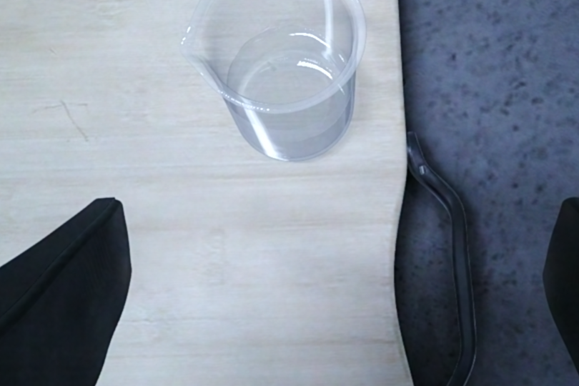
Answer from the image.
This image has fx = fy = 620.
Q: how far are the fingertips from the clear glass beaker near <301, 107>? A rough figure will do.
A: 5 centimetres.
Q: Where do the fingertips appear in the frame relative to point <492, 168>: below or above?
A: Below.
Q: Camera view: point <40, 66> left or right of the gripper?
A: Left.
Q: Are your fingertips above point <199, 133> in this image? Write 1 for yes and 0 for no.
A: 0.
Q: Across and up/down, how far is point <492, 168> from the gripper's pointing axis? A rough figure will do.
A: 6 centimetres right, 5 centimetres down.
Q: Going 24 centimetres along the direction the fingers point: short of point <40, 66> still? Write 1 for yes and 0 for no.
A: 0
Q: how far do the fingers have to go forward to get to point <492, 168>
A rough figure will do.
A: 11 centimetres.
